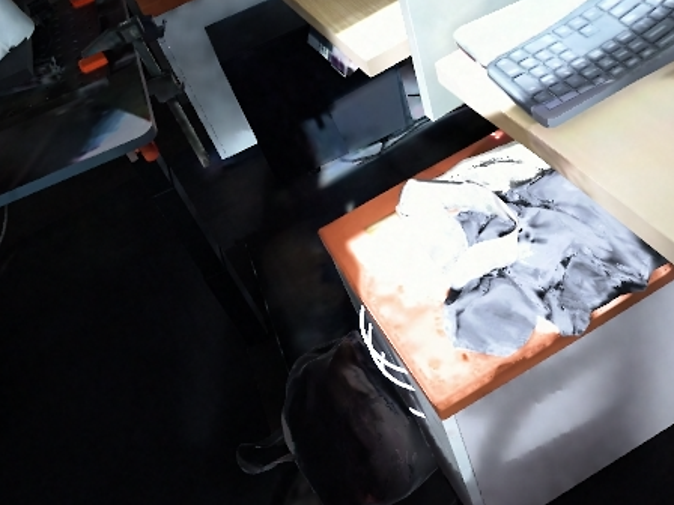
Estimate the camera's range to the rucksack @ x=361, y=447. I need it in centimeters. The camera is 104.5 centimeters from the rucksack @ x=361, y=447.
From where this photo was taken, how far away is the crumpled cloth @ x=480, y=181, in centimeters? The camera is 107.0 centimeters from the crumpled cloth @ x=480, y=181.
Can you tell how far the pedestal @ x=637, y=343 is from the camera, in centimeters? I'd say 103.0 centimeters.
